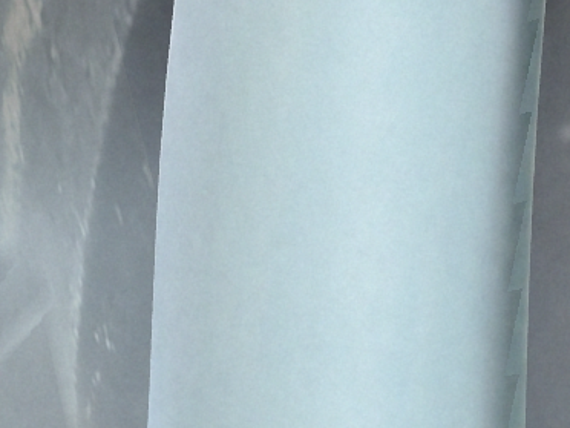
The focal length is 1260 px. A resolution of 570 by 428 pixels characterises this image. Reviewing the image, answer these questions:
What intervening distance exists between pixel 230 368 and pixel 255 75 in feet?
0.068

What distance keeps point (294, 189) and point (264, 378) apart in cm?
1.4

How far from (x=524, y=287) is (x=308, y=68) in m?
0.022

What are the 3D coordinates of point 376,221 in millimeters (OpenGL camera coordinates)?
(6, -1, -86)

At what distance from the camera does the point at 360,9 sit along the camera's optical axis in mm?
83

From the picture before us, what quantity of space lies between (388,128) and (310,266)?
11mm

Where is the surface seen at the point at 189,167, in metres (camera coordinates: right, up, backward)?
(-0.007, 0.003, -0.088)

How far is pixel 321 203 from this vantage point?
0.281 feet

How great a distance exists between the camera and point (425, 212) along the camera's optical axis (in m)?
0.085

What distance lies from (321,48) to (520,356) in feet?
0.088

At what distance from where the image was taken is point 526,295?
0.298 ft

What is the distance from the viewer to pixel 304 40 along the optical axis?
0.084 metres

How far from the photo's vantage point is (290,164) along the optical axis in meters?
0.086

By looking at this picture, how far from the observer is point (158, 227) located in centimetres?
9.1

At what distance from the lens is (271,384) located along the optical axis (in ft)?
0.291

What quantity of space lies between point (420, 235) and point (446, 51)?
0.012 metres

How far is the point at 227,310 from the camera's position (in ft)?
0.290

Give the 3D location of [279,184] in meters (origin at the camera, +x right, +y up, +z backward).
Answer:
(0.000, 0.002, -0.086)
